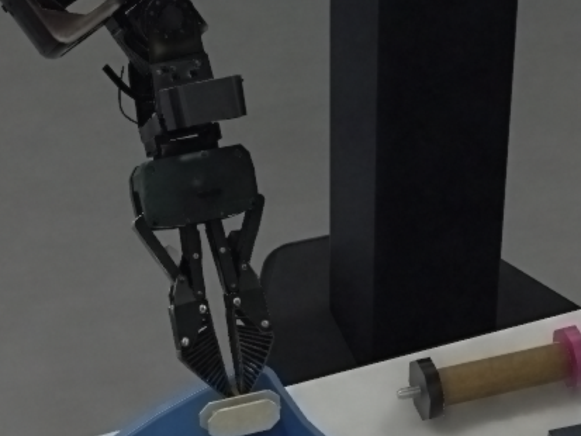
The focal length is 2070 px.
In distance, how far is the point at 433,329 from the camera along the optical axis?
7.596 ft

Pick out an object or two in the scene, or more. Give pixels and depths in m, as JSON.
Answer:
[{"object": "black end cap", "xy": [422, 373], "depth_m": 1.614}, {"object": "end disc", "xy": [576, 356], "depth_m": 1.638}, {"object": "core", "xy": [476, 374], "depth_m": 1.628}]

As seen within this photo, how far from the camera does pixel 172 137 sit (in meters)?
1.40

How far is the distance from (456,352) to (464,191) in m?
0.52

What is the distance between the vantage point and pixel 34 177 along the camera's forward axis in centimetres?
320.5

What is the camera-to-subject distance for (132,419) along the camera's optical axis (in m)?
2.78

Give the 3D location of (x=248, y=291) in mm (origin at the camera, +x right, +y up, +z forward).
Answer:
(-29, -51, 1415)

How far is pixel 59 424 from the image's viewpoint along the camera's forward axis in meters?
2.77

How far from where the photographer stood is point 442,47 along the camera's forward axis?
2083 millimetres

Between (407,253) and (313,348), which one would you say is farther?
(313,348)

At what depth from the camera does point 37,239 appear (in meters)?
3.08

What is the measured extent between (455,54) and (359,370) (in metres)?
0.51

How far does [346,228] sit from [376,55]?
302 mm

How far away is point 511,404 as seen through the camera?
5.428ft

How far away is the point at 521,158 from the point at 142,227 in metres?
1.90

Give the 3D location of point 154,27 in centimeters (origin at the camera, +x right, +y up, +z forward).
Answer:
(-9.1, 12.7, 137.7)
